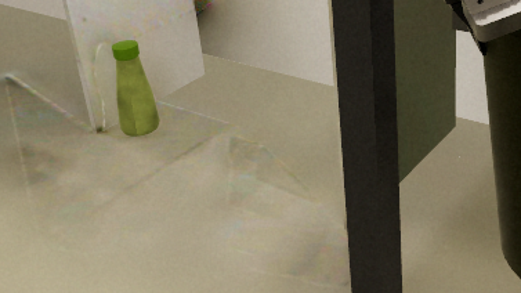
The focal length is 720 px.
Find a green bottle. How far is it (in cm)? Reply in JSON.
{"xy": [134, 89], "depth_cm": 180.6}
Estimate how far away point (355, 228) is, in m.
1.020
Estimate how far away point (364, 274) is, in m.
1.047
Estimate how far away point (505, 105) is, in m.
0.675
